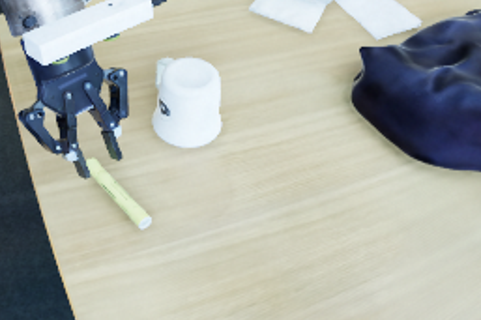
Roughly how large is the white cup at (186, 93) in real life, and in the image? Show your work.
True size: about 11.8 cm
Edges: (186, 58), (186, 147)
Apparent size = 147 - 58 = 89 px
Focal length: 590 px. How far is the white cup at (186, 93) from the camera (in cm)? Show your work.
Depth = focal length * true size / apparent size = 590 * 11.8 / 89 = 78.2 cm
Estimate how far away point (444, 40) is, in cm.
97.0
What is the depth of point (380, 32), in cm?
103.3
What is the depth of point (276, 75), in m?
0.915
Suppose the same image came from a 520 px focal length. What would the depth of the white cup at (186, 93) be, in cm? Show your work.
Depth = focal length * true size / apparent size = 520 * 11.8 / 89 = 68.9 cm
